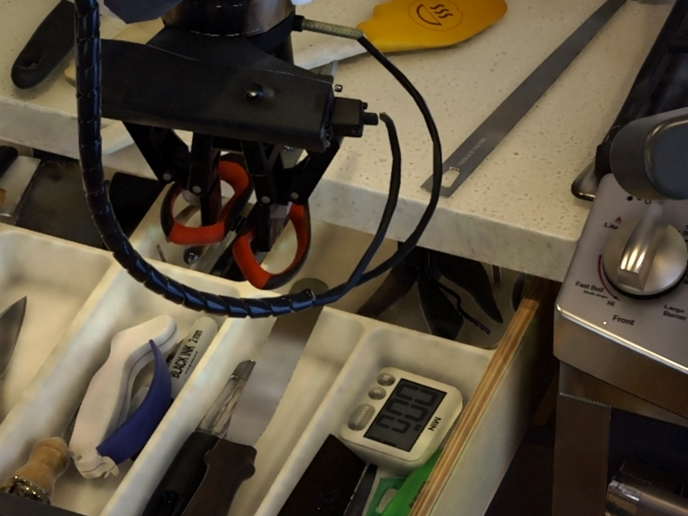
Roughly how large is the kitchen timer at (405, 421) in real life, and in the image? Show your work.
Actual size ≈ 6.4 cm
Edges: (363, 394), (439, 443)
Size in pixels = sqrt((439 - 363)^2 + (443 - 394)^2) = 90 px
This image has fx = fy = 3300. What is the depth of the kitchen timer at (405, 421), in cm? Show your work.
Depth = focal length * actual size / size in pixels = 3300 * 6.4 / 90 = 234.7 cm
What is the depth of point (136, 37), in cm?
227.6
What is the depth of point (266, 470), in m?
2.189
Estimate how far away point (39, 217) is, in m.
2.383
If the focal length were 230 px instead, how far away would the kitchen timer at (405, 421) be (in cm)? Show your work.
Depth = focal length * actual size / size in pixels = 230 * 6.4 / 90 = 16.4 cm
